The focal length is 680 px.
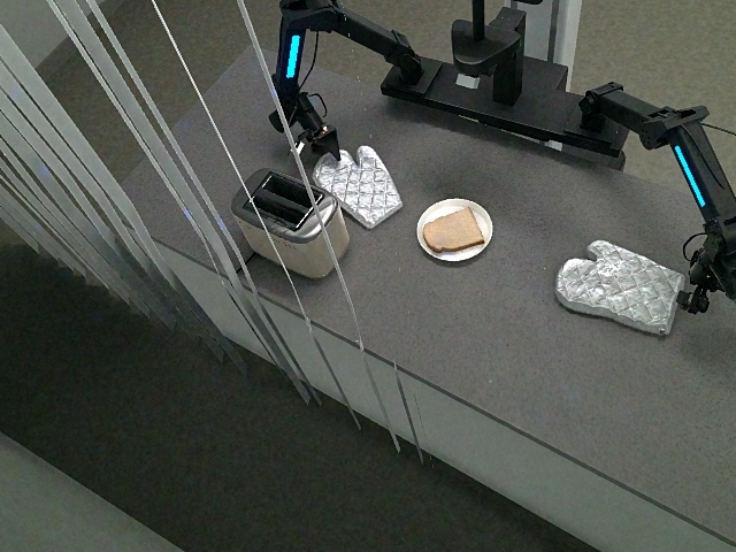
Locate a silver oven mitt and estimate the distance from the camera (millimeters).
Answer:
[332,174], 1814 millimeters

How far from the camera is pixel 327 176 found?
5.942ft

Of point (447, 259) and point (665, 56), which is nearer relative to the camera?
point (447, 259)

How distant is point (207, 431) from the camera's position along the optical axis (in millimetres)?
2401

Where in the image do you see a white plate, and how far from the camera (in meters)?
(436, 209), 1.750 meters

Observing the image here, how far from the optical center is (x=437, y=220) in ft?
5.629

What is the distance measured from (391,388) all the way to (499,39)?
35.94 inches

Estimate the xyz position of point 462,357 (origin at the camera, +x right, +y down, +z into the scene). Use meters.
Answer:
(0.216, 0.184, 1.539)

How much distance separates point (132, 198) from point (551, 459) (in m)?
1.327

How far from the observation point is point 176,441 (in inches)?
94.54

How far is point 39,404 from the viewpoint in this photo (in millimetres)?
2561

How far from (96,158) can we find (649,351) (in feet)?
4.149

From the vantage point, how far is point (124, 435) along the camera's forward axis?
8.015ft

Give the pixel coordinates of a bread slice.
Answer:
(467,235)

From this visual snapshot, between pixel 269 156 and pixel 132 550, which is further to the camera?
pixel 269 156

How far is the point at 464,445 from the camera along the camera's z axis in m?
1.877

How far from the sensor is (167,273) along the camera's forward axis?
73.90 inches

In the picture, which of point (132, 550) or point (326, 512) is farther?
point (326, 512)

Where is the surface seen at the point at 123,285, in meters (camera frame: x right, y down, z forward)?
(-0.893, 0.036, 2.474)

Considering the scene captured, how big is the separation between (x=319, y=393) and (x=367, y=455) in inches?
11.35

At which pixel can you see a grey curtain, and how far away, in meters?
(96,168), 1.444 meters
